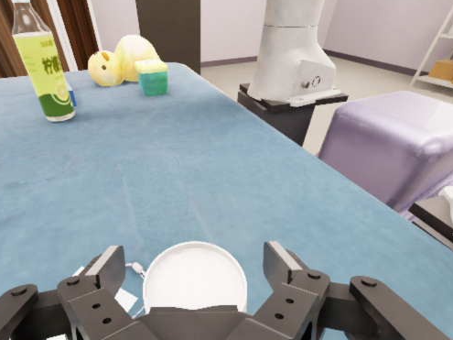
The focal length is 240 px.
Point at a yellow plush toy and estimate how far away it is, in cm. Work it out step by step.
Position in the image: (137, 49)
Edges: (93, 79), (153, 46)
Apparent size = √((153 − 93)² + (79 − 46)²) = 68 px
Actual size ≈ 19.4 cm
Distance from the camera = focal length × actual size / apparent size = 240 × 19.4 / 68 = 68.5 cm
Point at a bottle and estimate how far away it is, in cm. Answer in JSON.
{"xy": [59, 104], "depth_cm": 47.5}
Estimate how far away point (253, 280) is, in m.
0.221
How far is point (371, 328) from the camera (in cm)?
9.0
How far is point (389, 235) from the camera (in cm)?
25.7
